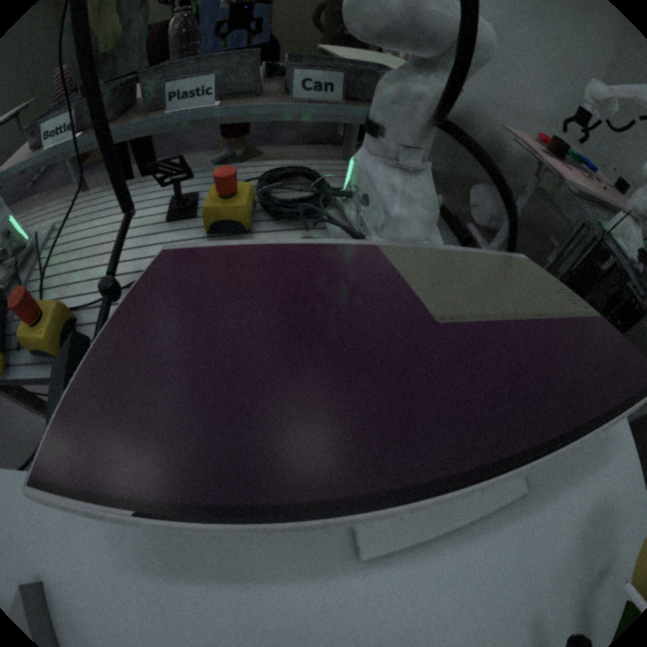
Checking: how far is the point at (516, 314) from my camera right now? 26.8 centimeters
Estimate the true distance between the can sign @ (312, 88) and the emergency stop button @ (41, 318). 66.1 centimeters
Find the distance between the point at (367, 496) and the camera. 12.1 centimeters
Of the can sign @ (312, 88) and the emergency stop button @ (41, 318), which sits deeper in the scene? the can sign
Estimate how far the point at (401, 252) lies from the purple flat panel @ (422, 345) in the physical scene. 19.6 centimeters
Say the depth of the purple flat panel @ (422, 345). 21.6 centimeters
